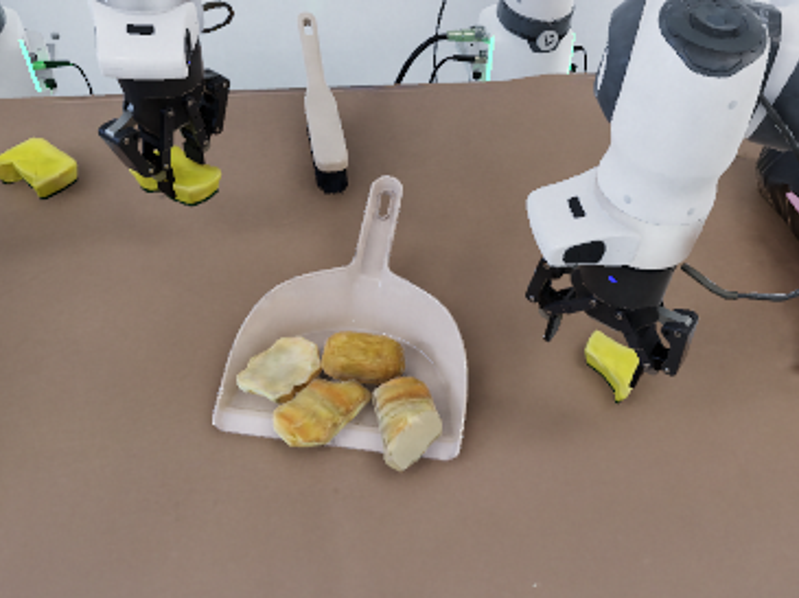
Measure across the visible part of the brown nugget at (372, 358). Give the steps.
Physical span ≈ 7.7 cm
Edge pixels: (324, 352), (404, 363)
Span in the image = √((404 - 324)² + (363 - 352)²) = 81 px
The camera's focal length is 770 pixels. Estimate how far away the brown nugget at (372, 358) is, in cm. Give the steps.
Depth = focal length · physical span / span in the image = 770 · 7.7 / 81 = 73.2 cm
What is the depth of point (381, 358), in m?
0.739
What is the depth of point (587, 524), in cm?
70.1
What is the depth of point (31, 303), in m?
0.771
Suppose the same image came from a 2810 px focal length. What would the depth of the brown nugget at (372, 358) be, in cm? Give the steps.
Depth = focal length · physical span / span in the image = 2810 · 7.7 / 81 = 267.1 cm
